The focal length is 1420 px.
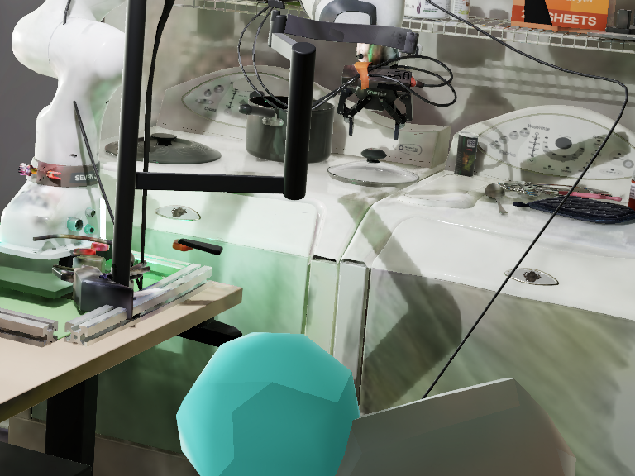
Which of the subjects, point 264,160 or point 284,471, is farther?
point 264,160

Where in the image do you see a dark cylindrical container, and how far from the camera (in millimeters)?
[469,154], 2972 millimeters

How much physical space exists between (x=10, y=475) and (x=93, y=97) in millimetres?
638

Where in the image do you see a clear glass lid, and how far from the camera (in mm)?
(362,177), 2837 mm

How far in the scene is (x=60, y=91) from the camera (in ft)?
7.82

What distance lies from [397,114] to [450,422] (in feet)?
5.98

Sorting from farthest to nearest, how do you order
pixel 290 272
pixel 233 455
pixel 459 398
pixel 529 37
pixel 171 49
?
pixel 171 49 > pixel 529 37 > pixel 290 272 > pixel 459 398 > pixel 233 455

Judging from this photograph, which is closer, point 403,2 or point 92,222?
point 92,222

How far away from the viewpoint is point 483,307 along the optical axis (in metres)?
2.47

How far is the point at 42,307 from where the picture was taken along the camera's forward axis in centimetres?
228.9

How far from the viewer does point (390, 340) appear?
8.377ft

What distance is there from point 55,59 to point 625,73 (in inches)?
56.47

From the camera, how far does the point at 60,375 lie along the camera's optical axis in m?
2.01

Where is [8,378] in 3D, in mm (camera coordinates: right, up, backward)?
(-428, -196, -1971)

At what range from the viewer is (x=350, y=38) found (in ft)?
7.85

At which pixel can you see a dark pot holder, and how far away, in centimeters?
(579,206), 273.5 centimeters

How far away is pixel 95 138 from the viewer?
2.45 metres

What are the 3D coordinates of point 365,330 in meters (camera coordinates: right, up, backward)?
(0.088, -0.168, -2.571)

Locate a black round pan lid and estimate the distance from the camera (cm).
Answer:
[167, 154], 289.3 cm

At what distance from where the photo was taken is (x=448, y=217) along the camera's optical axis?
2.62m

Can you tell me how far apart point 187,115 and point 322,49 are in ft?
1.37
